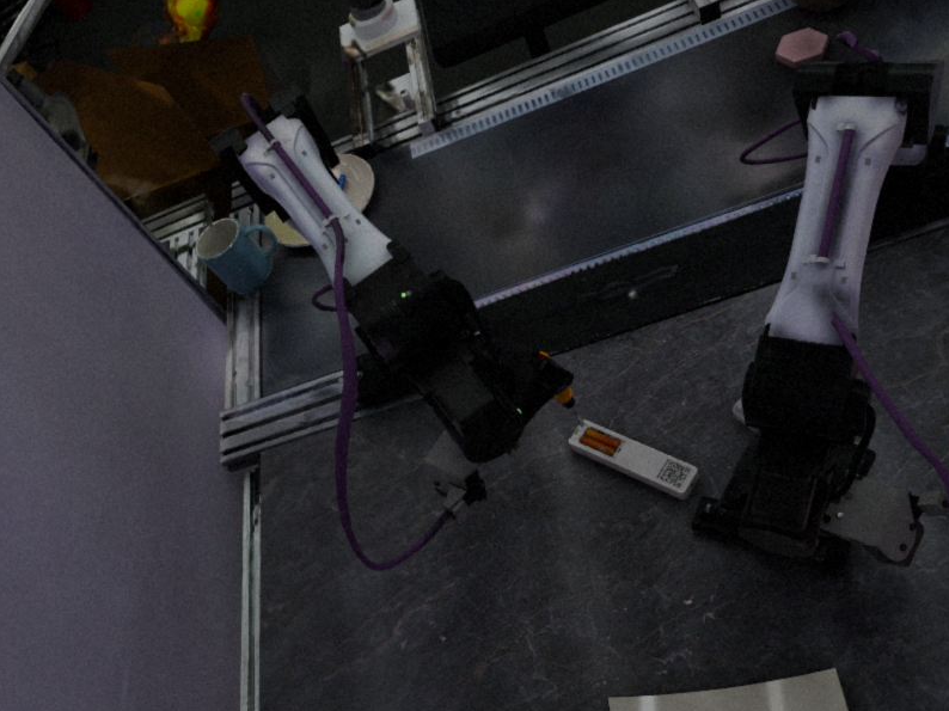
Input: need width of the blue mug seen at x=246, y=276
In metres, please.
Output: 0.119
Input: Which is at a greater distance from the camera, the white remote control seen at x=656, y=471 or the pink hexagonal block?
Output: pink hexagonal block
